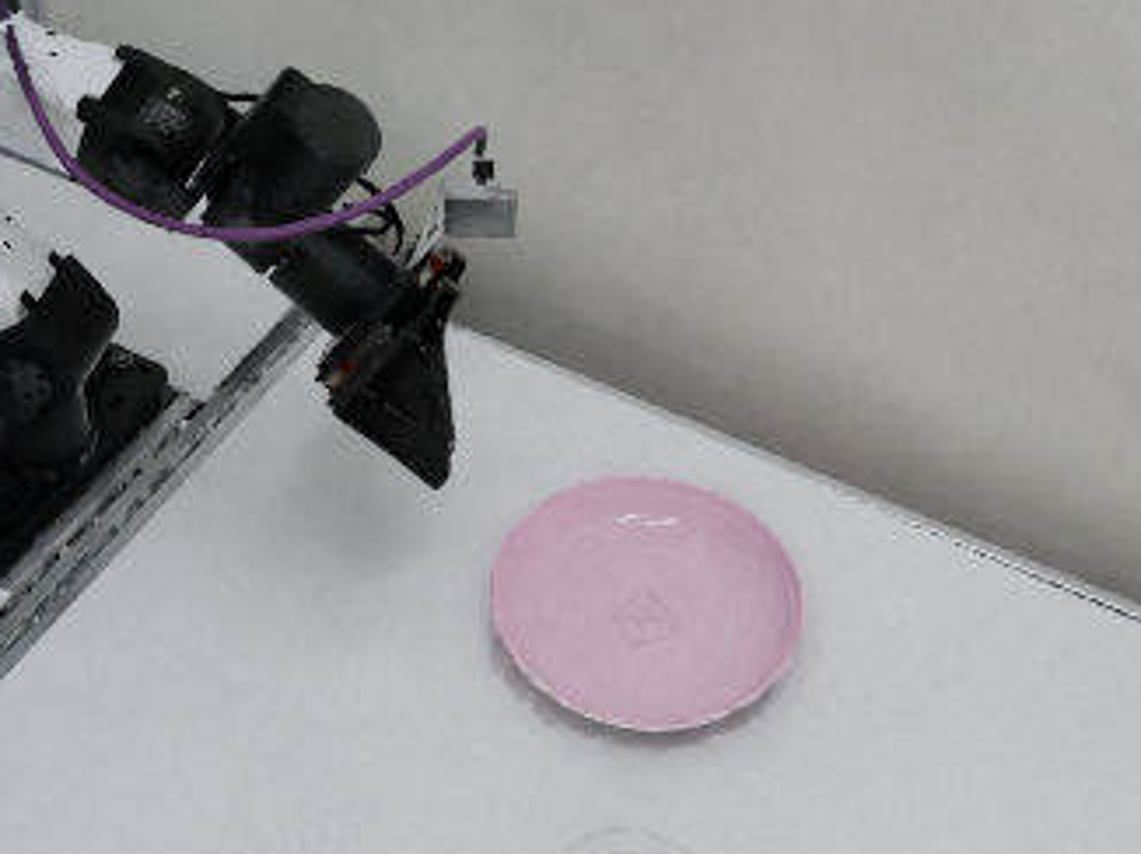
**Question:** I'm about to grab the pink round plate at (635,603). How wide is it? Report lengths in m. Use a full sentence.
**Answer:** In reality, the pink round plate at (635,603) is 0.20 m wide.

